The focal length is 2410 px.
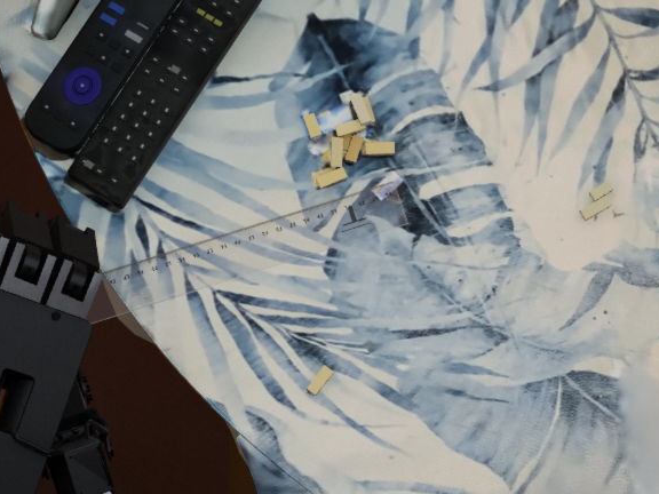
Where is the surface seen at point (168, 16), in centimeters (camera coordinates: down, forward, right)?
(-14.8, 155.2, -10.3)

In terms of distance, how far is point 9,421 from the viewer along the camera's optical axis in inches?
54.93

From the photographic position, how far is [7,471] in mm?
1388

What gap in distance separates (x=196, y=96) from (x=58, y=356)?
9.11 inches

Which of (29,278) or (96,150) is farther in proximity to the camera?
(96,150)

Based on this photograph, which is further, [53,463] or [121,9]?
[121,9]

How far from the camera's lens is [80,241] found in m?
1.437

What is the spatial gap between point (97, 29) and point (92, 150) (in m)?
0.079

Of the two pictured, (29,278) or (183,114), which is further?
(183,114)

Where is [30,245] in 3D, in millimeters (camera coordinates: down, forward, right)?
(-1, 1403, -174)

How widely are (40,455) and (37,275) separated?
10.4 centimetres

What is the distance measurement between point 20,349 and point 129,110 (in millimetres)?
214

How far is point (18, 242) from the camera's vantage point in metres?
1.386

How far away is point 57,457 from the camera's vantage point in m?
1.406

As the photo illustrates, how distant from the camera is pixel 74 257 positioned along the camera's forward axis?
141.2 cm

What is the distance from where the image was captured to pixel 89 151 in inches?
60.33

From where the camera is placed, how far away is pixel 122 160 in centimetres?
153.1
